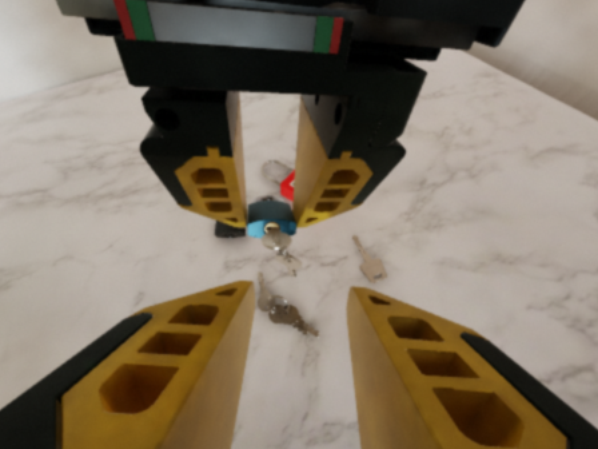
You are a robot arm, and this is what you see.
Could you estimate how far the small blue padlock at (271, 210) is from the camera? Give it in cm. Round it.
13 cm
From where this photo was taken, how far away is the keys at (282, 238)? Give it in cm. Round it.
11 cm
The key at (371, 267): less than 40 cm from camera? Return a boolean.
true
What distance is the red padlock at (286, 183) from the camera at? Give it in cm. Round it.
27 cm
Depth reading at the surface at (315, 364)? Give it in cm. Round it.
21 cm
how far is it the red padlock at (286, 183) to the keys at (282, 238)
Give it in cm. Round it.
17 cm
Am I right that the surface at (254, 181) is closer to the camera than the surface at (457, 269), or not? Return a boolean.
false
